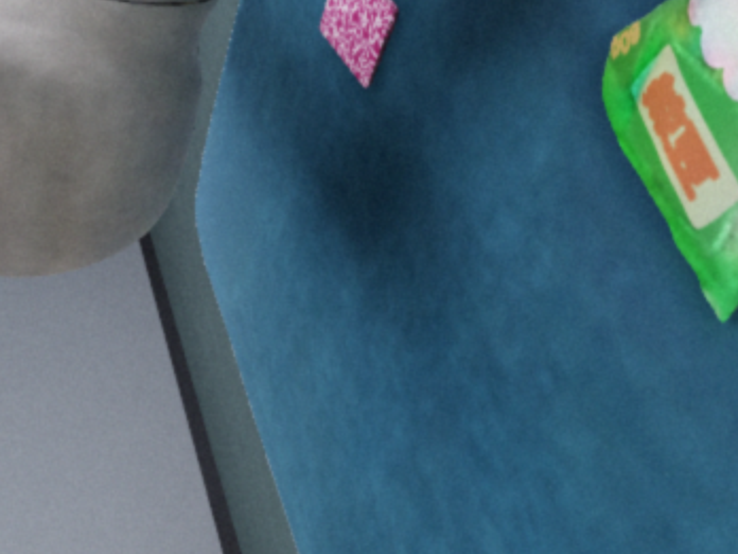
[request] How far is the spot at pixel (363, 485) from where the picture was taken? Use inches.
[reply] ~16.3 inches
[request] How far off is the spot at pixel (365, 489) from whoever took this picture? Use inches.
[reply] ~16.2 inches
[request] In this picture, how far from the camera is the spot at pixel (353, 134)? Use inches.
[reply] ~15.1 inches
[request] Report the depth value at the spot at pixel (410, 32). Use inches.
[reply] ~12.3 inches
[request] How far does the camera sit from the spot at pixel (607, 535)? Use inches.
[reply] ~8.6 inches
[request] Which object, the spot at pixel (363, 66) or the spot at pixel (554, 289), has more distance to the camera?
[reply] The spot at pixel (363, 66)
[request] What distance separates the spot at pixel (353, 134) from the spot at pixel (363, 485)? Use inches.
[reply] ~9.9 inches
